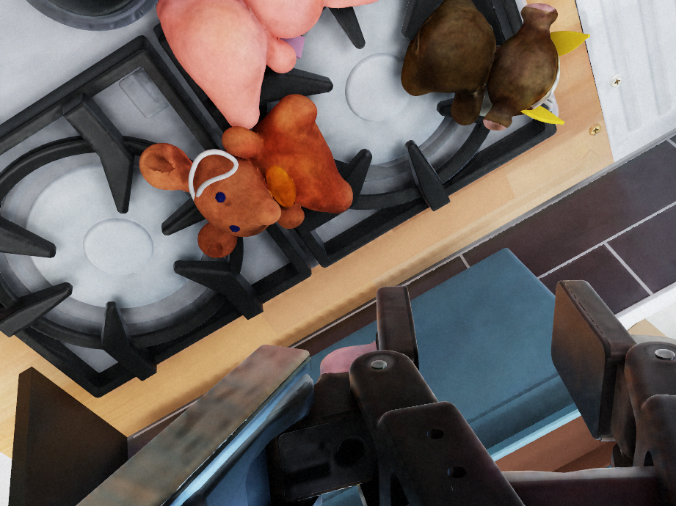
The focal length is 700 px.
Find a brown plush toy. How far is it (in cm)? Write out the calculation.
Position in the image: (529, 67)
Opposite edges: (407, 47), (559, 74)
Size in pixels = sqrt((559 - 407)**2 + (74 - 47)**2) = 154 px
Physical size ~ 6.2 cm
Depth = focal length * physical size / size in pixels = 700 * 6.2 / 154 = 28.2 cm
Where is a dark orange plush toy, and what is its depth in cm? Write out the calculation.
Position in the image: (300, 171)
Opposite edges: (226, 129), (264, 229)
Size in pixels = sqrt((264 - 226)**2 + (229 - 129)**2) = 107 px
Physical size ~ 4.2 cm
Depth = focal length * physical size / size in pixels = 700 * 4.2 / 107 = 27.5 cm
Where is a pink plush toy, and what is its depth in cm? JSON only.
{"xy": [264, 15], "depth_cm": 25.0}
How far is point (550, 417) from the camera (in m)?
0.264
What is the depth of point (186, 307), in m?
0.371
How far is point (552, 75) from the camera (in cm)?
28.0
